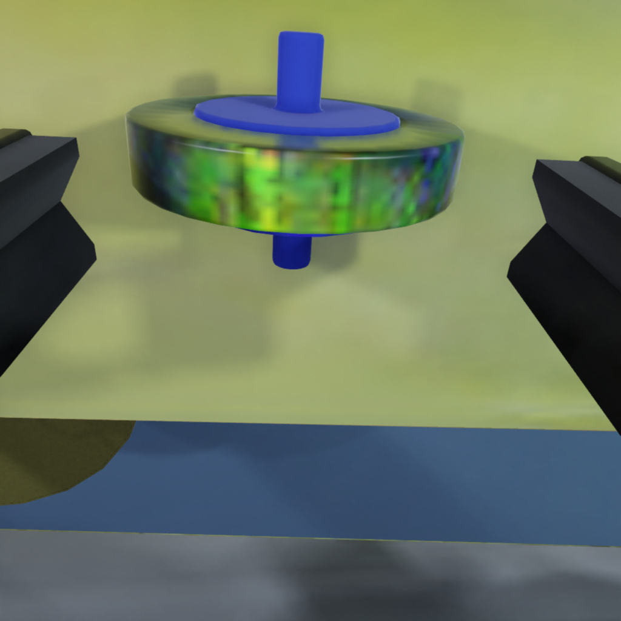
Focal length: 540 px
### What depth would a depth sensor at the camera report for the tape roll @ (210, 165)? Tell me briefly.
About 0.076 m.

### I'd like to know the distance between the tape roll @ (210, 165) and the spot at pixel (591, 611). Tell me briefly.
About 0.068 m.

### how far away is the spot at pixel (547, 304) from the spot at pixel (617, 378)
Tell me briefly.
Close to 0.020 m.

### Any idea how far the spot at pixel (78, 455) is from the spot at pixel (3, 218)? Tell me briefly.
Roughly 0.733 m in a straight line.

